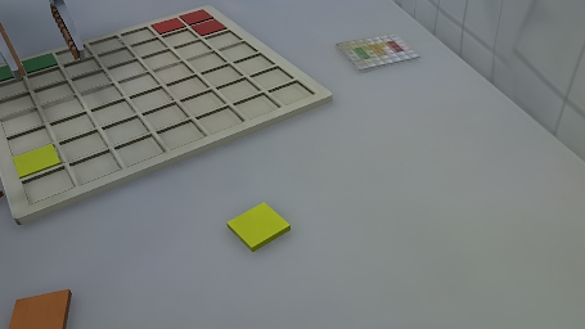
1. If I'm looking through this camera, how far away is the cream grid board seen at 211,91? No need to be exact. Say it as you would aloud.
sixteen inches
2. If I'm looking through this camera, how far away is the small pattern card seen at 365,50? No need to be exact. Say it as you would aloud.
eighteen inches
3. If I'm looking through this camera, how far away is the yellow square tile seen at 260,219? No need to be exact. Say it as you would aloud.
twelve inches
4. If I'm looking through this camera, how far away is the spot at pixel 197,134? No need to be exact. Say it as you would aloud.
fifteen inches
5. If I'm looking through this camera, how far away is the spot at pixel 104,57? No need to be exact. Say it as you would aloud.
nineteen inches
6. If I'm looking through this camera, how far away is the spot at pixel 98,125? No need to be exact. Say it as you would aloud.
fifteen inches
